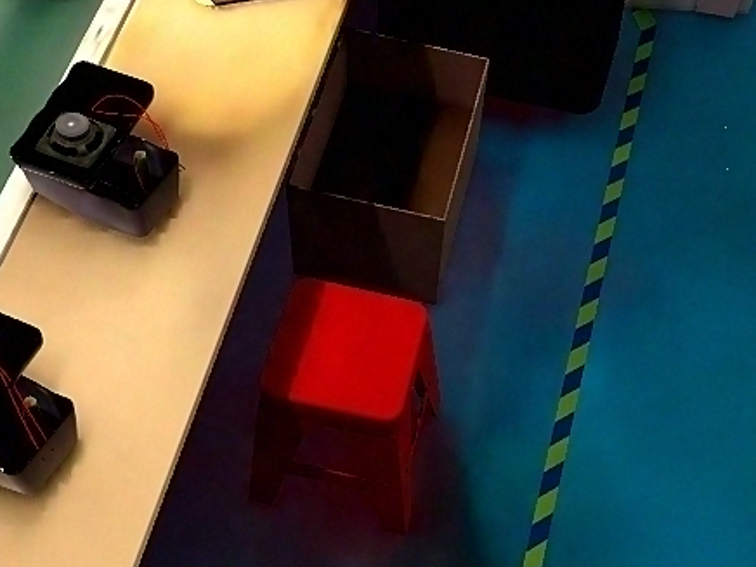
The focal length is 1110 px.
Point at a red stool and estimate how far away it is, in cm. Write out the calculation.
Pixel: (333, 349)
Edge pixels: (329, 481), (372, 291)
Size in pixels = √((372 − 329)² + (481 − 291)²) = 195 px
True size ≈ 40.8 cm
Depth = focal length × true size ÷ size in pixels = 1110 × 40.8 ÷ 195 = 232.2 cm
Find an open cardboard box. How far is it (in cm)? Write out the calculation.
Pixel: (335, 243)
Edge pixels: (300, 145), (467, 183)
Size in pixels = √((467 − 300)² + (183 − 145)²) = 171 px
True size ≈ 41.9 cm
Depth = focal length × true size ÷ size in pixels = 1110 × 41.9 ÷ 171 = 272.0 cm
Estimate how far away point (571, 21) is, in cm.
280.5
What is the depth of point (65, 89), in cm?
185.9
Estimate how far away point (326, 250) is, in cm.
263.4
